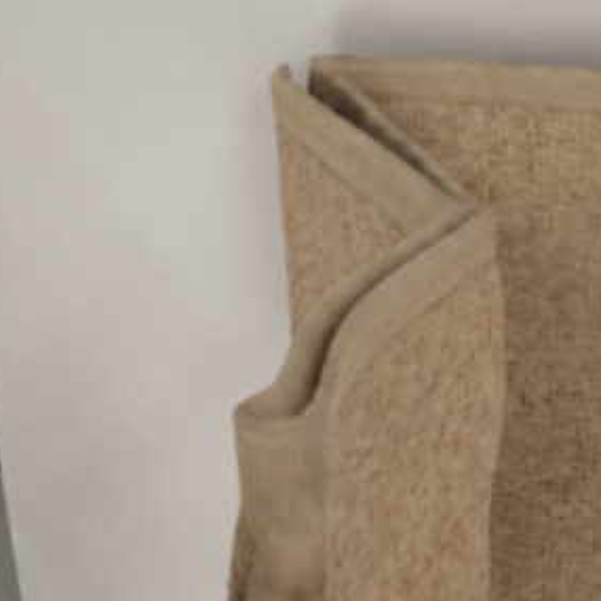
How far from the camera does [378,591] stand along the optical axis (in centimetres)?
22.4

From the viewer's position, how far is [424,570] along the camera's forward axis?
23.8cm

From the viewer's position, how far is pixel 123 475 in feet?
1.321

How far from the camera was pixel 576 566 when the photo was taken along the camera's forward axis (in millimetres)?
336

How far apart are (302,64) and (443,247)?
13.0 cm

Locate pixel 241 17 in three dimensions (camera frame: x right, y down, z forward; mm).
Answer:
(-14, -69, 334)

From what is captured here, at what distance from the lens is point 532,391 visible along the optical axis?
325mm

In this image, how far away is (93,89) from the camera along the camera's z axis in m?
0.356

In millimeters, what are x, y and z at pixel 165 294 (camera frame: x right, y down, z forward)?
(-37, -2, 373)

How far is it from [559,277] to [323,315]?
0.460 ft

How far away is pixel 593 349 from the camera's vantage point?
0.317 metres

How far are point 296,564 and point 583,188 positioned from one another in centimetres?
18.0

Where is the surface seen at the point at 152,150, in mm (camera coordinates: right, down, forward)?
(-38, -39, 357)

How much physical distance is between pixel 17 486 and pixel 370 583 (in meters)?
0.221

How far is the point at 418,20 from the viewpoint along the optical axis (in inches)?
12.56

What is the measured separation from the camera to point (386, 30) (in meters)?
0.323
